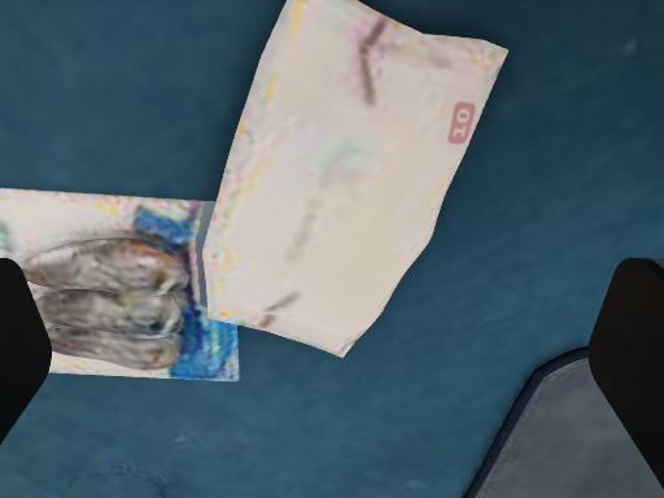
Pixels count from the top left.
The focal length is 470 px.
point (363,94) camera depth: 190 millimeters
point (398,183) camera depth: 206 millimeters
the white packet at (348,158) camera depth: 199 millimeters
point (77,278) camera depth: 243 millimeters
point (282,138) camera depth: 200 millimeters
